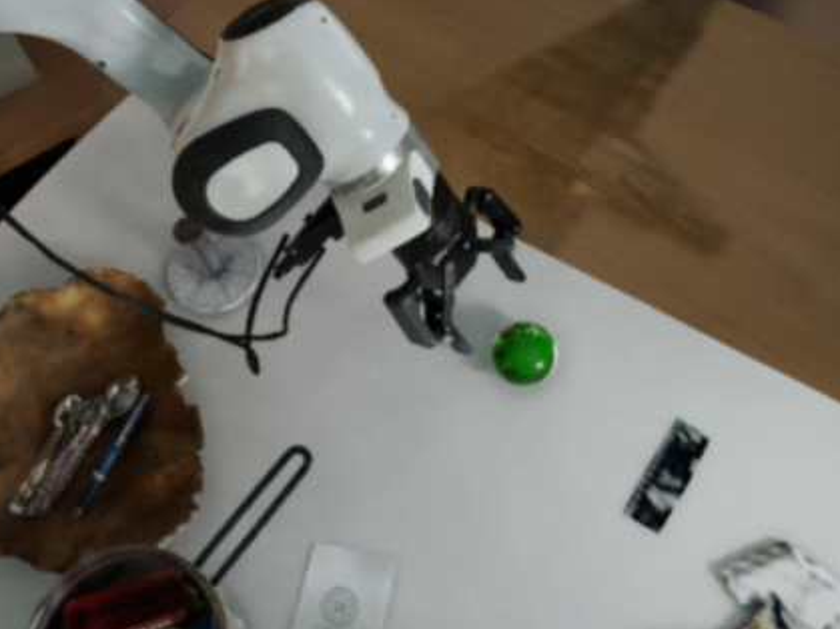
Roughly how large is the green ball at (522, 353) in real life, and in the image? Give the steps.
Physical size: about 6.6 cm
Edge pixels: (489, 353), (557, 353)
Size in the image = 557 - 489 = 68 px
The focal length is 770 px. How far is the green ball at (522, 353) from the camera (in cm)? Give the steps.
Distance from the camera = focal length * physical size / size in the image = 770 * 6.6 / 68 = 74.7 cm
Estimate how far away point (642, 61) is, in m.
1.856
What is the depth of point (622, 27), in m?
1.902
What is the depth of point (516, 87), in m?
1.850
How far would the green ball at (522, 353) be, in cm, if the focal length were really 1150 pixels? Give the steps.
Distance from the camera = focal length * physical size / size in the image = 1150 * 6.6 / 68 = 111.6 cm
